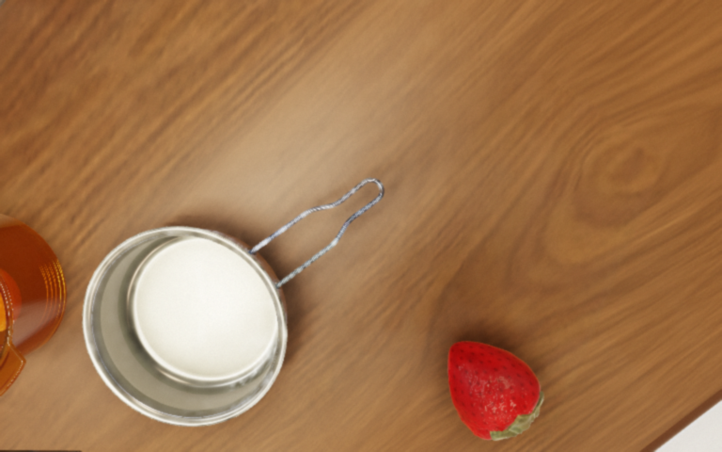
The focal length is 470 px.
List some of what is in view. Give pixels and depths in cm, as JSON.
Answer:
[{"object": "silver pan", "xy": [175, 293], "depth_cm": 24.3}, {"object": "red toy strawberry", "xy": [503, 399], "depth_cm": 20.1}]

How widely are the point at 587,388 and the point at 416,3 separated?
207mm

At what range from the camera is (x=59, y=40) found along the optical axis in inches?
8.99

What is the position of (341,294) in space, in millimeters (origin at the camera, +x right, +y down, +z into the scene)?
(-10, 35, 239)

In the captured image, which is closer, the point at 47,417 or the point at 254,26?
the point at 254,26

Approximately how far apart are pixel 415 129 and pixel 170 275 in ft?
0.472

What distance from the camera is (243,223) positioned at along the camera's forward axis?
0.777ft

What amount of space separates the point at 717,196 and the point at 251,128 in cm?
22.5

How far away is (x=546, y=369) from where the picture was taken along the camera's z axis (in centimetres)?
23.9

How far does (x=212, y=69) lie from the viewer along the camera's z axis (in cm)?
22.6

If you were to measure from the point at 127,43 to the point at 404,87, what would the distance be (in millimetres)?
135

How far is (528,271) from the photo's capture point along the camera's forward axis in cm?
23.2

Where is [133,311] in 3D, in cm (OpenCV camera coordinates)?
(-11.9, 4.4, 24.6)

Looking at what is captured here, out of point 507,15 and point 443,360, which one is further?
point 443,360

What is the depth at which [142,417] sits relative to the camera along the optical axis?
0.840 ft

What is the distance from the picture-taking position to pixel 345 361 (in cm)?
24.5

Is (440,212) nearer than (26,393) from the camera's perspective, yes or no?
Yes

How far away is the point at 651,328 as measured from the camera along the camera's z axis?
23.3 centimetres
